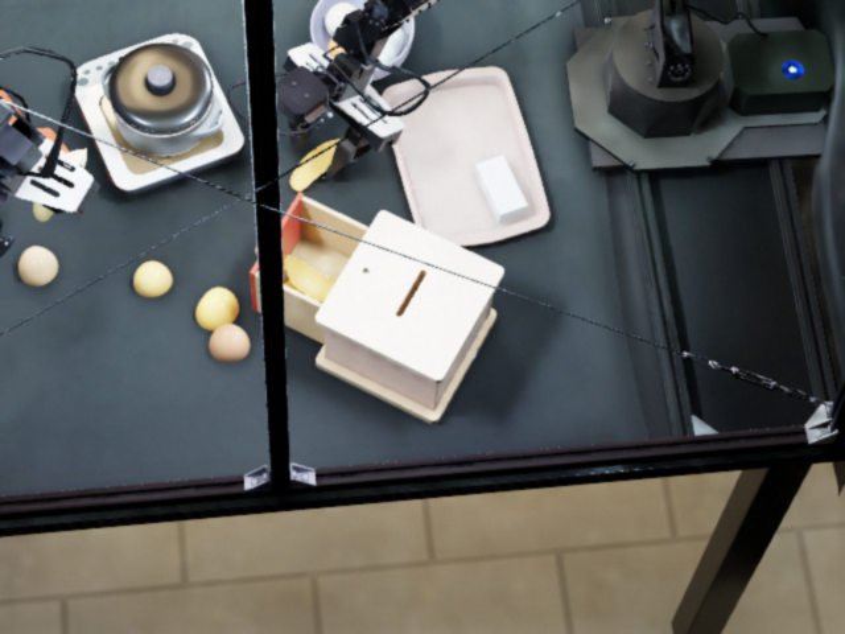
Next: overall length of the white block. [meters] Leave out the unit. -> 0.07
Could you tell me the width of the black lid? [meters] Leave out the unit. -> 0.11
How far is the black lid from me, looking through this camera? [meters] Leave out the unit. -> 2.36
If I'm looking through this camera, how far away is the white block? [meters] Leave out the unit. -> 2.41
I'm curious how wide the white block is. [meters] Leave out the unit. -> 0.04
